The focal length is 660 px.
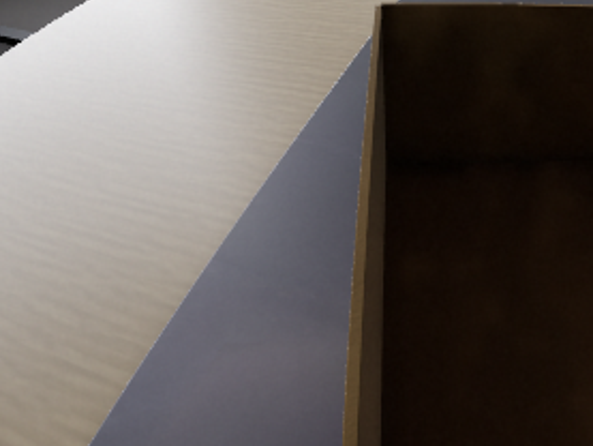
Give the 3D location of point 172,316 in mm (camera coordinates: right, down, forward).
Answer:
(-52, 39, 270)

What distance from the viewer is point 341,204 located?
0.314m

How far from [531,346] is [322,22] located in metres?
0.334

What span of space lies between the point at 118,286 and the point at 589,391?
0.653ft

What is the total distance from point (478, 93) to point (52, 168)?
241 millimetres

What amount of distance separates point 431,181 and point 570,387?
13.1 cm

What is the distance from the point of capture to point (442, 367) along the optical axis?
0.754 feet

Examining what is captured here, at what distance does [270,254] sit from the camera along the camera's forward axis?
0.293m

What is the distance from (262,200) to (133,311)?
85 millimetres

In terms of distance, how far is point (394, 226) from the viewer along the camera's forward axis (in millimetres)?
292

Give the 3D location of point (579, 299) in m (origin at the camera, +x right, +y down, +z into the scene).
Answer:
(0.110, 0.032, 0.244)

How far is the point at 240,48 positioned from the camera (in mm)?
466

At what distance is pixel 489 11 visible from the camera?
270mm

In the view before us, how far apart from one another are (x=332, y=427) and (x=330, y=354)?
3.2 cm

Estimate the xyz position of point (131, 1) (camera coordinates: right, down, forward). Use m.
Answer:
(-0.156, -0.196, 0.571)

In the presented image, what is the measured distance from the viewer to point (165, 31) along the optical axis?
19.93 inches

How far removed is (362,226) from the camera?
16.6 centimetres

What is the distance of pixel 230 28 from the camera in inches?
19.53
